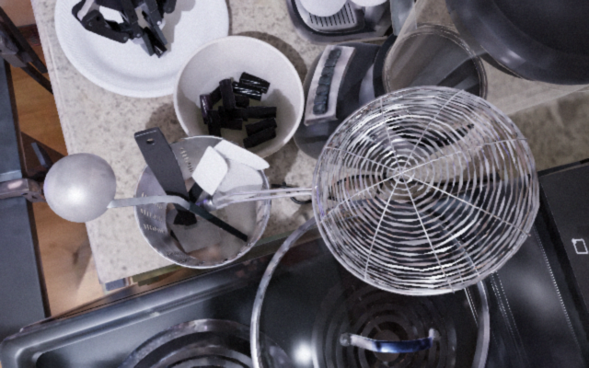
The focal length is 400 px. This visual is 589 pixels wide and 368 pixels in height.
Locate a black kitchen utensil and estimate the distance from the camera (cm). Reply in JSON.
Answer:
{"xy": [160, 151], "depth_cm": 32.6}

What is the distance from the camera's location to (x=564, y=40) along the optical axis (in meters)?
0.240

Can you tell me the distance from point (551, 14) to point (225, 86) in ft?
1.224

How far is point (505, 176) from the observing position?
24.3cm

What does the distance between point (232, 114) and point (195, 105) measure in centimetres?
4.9

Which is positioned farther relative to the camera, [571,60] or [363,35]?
[363,35]

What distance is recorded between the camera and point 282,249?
45.3 cm

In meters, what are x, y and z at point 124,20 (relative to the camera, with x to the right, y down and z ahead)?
(-0.205, -0.198, 0.483)

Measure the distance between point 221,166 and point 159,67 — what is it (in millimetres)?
268

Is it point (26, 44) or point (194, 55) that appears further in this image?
point (26, 44)

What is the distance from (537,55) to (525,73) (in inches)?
0.50

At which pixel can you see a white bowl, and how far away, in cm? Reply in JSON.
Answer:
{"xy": [205, 59], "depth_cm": 49.8}

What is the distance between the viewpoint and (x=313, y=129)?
497 mm

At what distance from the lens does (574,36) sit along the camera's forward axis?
24.2cm

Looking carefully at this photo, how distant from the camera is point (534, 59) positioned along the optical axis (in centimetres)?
23.0

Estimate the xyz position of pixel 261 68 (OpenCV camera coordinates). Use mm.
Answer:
(-43, -153, 529)

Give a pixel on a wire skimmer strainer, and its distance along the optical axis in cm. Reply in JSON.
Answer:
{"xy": [210, 206], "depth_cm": 41.6}

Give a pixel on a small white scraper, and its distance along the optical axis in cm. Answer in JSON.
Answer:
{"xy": [205, 173], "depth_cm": 37.3}

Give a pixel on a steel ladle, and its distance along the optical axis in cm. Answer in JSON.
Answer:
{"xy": [78, 174], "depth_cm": 30.9}

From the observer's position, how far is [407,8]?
39.1 centimetres

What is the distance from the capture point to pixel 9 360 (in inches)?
16.24
